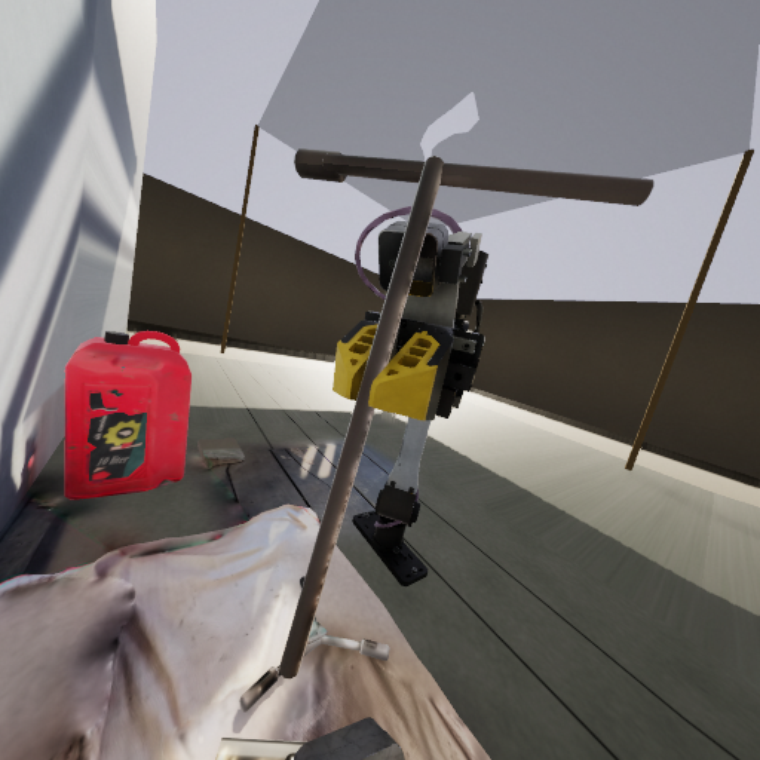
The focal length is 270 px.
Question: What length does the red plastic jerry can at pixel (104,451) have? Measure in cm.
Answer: 32.5

